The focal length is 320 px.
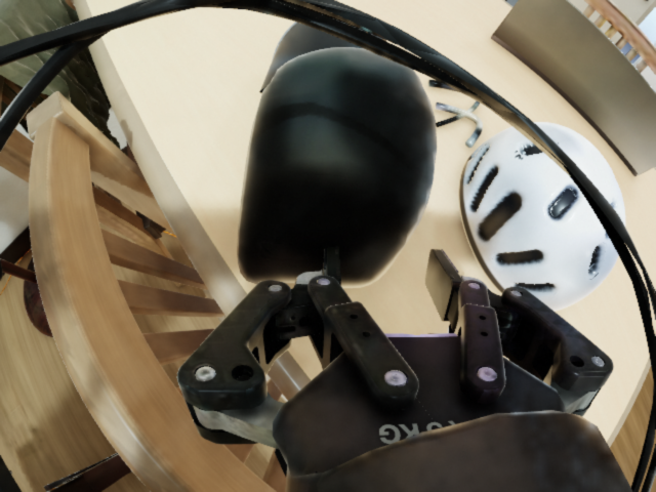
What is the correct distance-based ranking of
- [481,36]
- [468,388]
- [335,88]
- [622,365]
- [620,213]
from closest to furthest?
[468,388] < [335,88] < [620,213] < [622,365] < [481,36]

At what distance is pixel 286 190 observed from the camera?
0.157 metres

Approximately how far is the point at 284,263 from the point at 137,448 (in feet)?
0.397

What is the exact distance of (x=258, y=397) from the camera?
0.076 metres

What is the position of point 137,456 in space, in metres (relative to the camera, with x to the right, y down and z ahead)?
(-0.091, 0.101, 0.113)

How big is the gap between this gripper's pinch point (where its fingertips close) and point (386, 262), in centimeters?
1.0

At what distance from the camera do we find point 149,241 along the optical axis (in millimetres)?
609

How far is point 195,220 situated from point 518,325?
247 mm

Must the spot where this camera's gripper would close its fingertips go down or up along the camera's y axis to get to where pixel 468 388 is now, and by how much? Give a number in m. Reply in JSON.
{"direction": "down", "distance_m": 0.028}

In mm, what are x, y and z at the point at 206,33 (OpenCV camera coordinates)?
(-156, -273, 334)

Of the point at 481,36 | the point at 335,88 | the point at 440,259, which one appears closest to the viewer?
the point at 440,259

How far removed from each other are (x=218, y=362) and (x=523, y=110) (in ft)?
1.512

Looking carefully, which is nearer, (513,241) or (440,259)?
(440,259)

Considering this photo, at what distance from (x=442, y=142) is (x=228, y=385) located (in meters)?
0.320

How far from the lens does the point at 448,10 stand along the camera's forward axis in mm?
416

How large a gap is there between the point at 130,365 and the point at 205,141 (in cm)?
21.5

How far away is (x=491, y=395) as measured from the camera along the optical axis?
6.9 cm

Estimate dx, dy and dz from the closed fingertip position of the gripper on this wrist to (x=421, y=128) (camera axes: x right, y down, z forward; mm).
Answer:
(30, -83, 18)

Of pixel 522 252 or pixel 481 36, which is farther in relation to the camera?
pixel 481 36

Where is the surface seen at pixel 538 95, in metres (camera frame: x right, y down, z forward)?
(0.316, -0.225, 0.378)

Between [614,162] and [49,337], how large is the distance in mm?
1637

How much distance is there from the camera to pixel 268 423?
0.073m

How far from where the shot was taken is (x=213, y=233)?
0.260 m

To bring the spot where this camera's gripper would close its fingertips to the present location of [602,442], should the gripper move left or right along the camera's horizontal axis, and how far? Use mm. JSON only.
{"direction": "right", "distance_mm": 21}

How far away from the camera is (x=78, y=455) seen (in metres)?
0.739

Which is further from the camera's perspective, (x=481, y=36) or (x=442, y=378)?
(x=481, y=36)

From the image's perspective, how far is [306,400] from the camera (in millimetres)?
74
